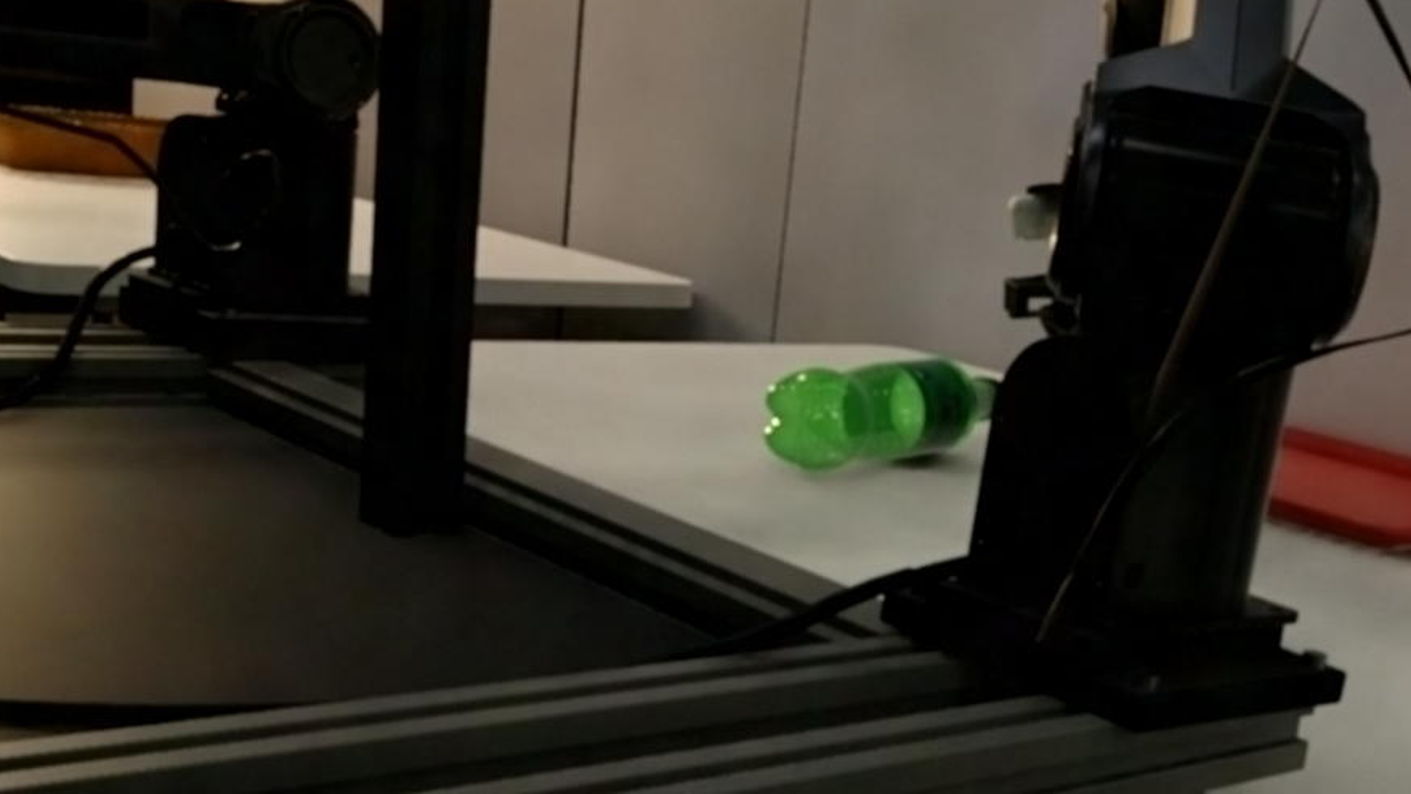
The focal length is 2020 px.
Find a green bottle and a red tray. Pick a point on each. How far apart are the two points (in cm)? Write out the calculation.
Green bottle: at (889, 422), depth ≈ 124.0 cm
Red tray: at (1379, 512), depth ≈ 132.2 cm
Difference in the image plane ≈ 32.1 cm
Depth difference = 132.2 - 124.0 = 8.2 cm
Total distance = √(difference in the image plane² + depth difference²) = √(32.1² + 8.2²) = 33.1 cm
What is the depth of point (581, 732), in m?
0.55
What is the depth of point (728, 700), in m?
0.59
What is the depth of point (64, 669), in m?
0.60
